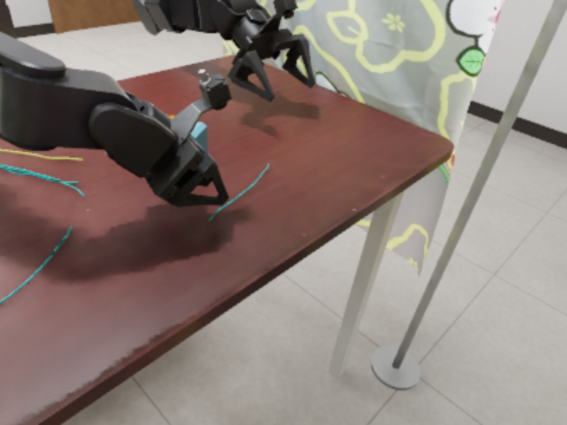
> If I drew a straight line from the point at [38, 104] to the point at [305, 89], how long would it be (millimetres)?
That's roughly 672 mm.
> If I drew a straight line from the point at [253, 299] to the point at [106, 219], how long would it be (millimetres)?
That's roughly 935 mm.
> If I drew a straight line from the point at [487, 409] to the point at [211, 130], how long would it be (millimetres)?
That's roughly 1063 mm.
